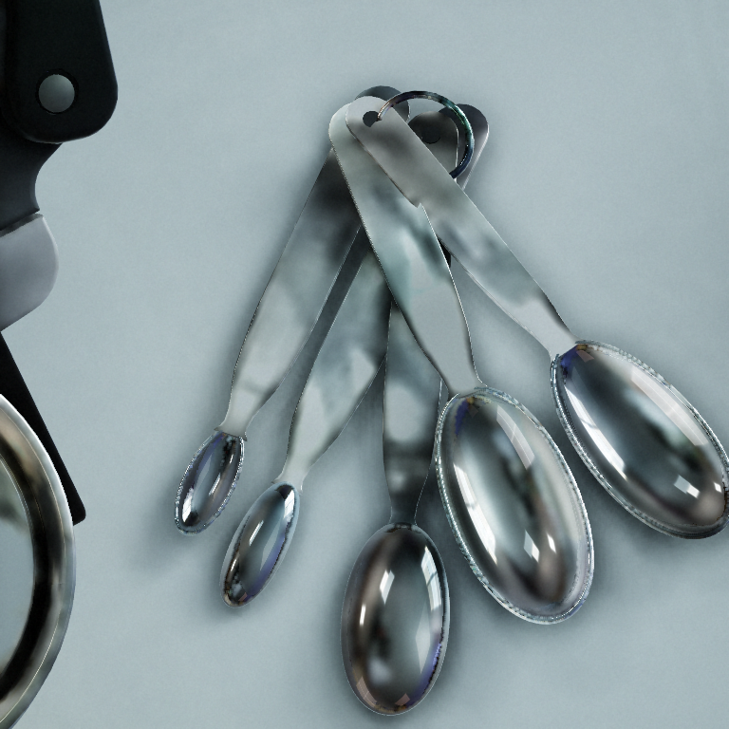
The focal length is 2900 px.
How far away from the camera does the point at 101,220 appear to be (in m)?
0.62

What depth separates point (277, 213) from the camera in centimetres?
62.1

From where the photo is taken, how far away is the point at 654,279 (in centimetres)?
62.1

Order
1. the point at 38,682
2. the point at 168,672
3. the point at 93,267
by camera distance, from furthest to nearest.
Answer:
the point at 93,267 → the point at 168,672 → the point at 38,682

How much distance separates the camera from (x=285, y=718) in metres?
0.57

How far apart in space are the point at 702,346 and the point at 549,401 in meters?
0.04

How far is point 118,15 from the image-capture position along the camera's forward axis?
25.24 inches

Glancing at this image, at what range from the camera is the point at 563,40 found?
2.124 ft

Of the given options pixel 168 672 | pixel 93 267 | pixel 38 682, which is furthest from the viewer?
pixel 93 267

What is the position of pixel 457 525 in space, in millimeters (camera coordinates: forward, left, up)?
(581, -19, -32)

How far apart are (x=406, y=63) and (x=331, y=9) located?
2.2 cm

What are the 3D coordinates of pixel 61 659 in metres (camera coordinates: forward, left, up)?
(0.570, 0.060, -0.058)

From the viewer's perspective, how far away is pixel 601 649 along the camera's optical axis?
580 mm

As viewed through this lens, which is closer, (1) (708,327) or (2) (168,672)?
(2) (168,672)

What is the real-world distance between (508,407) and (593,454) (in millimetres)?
20

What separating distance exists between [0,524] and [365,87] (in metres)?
0.31

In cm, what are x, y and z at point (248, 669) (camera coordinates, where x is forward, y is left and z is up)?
(57.2, 2.3, -6.0)

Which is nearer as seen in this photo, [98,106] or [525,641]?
[98,106]

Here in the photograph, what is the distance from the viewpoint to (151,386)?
599 millimetres

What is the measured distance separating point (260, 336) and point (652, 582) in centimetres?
9.5

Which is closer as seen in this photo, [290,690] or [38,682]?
[38,682]

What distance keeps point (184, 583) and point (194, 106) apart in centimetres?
11.3

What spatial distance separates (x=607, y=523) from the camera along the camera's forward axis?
0.59m
